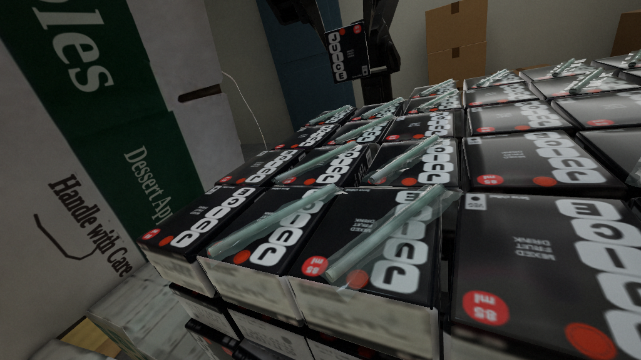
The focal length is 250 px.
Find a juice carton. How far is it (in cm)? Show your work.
Position in the image: (344, 59)
Edge pixels: (328, 57), (367, 48)
Span in the image = √((367 − 328)² + (57 − 48)²) = 40 px
True span ≈ 4.8 cm
Distance = focal length × true span / span in the image = 250 × 4.8 / 40 = 30.0 cm
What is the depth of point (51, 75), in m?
0.232
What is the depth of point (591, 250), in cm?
6.7
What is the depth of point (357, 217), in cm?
10.4
